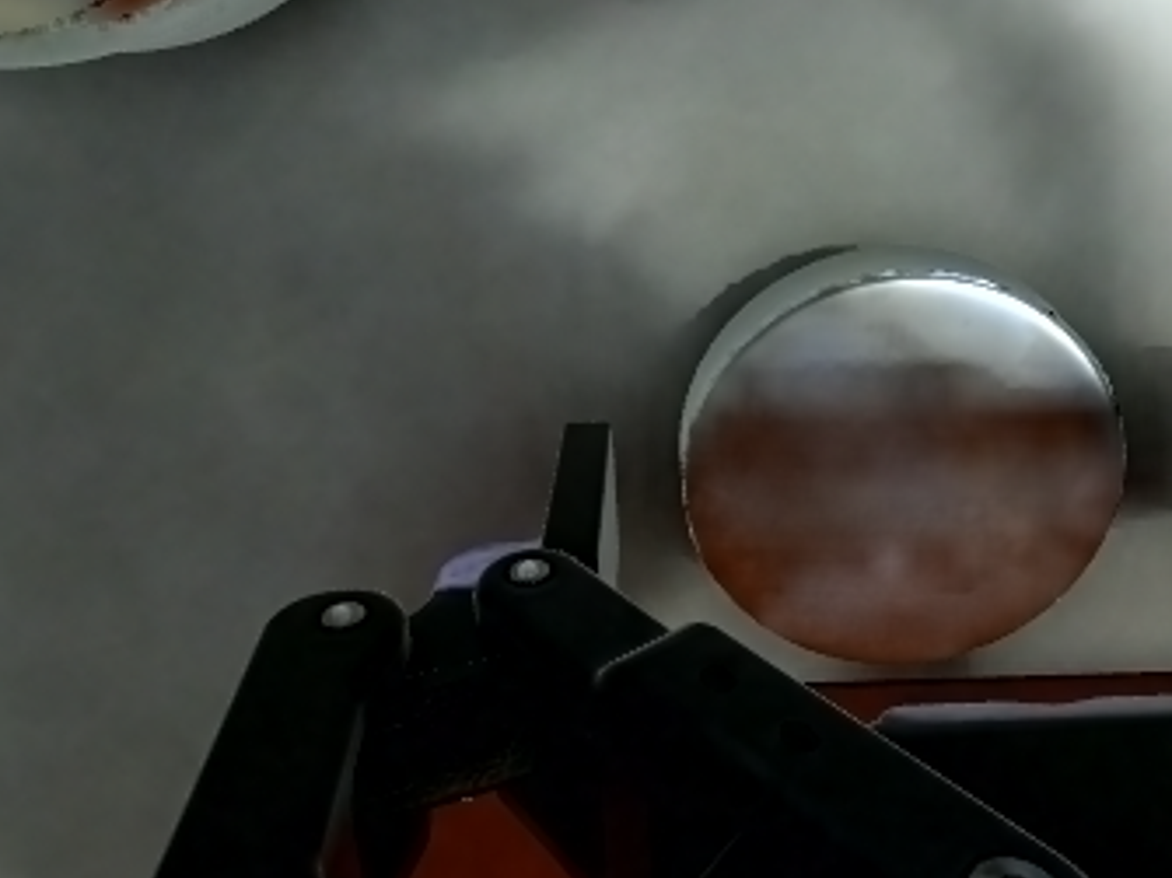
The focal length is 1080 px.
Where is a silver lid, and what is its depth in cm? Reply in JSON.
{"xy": [869, 533], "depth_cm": 15.7}
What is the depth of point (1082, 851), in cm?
7.9
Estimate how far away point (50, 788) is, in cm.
19.2
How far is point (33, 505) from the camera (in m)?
0.174
